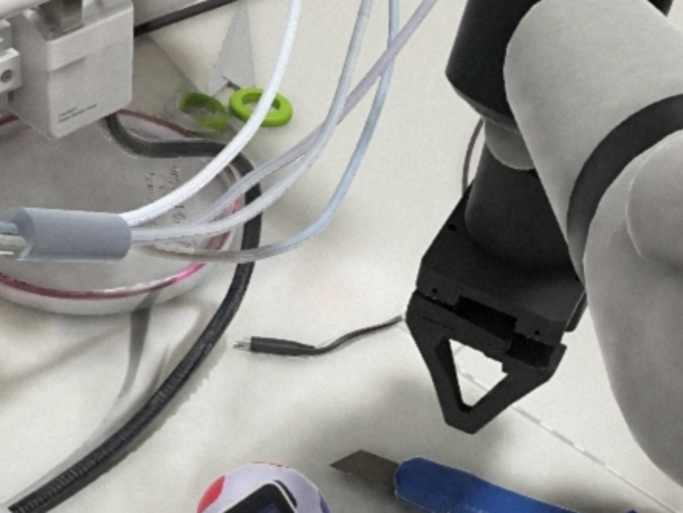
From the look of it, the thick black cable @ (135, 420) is 79 centimetres from the camera.
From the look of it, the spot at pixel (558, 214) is 41 centimetres from the camera.
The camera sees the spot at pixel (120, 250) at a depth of 43 centimetres.
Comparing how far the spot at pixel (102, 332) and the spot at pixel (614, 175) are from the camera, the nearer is the spot at pixel (614, 175).
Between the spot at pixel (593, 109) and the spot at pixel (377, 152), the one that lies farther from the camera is the spot at pixel (377, 152).
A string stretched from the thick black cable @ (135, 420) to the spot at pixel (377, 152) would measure 30 centimetres.
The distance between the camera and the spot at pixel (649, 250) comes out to 32 centimetres.
